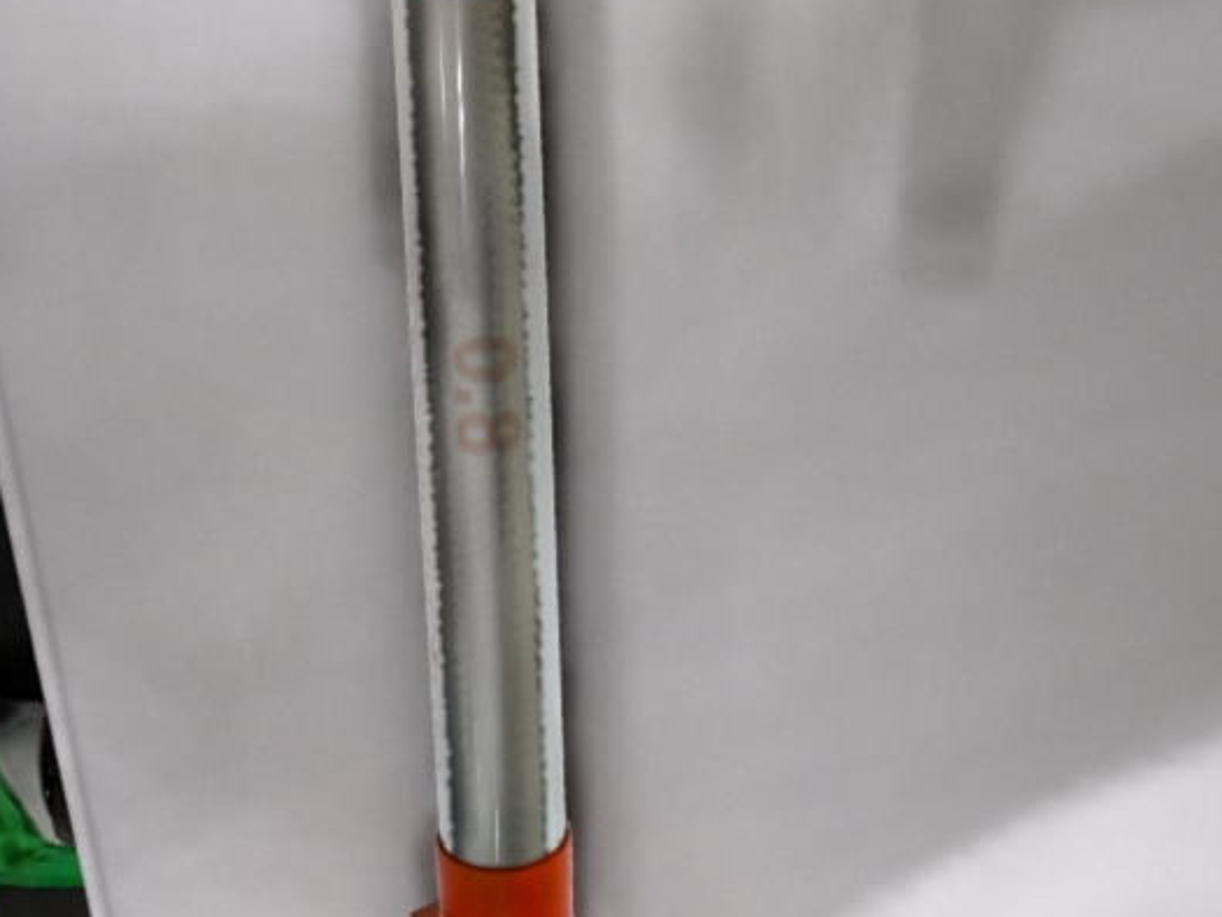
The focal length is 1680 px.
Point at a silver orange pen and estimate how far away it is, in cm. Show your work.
Position in the image: (499, 576)
Edge pixels: (414, 398), (549, 393)
Apparent size = √((549 − 414)² + (398 − 393)²) = 135 px
True size ≈ 1.0 cm
Distance from the camera = focal length × true size / apparent size = 1680 × 1.0 / 135 = 12.4 cm
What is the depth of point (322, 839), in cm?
16.2
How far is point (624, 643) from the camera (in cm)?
15.0
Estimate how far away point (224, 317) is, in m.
0.14
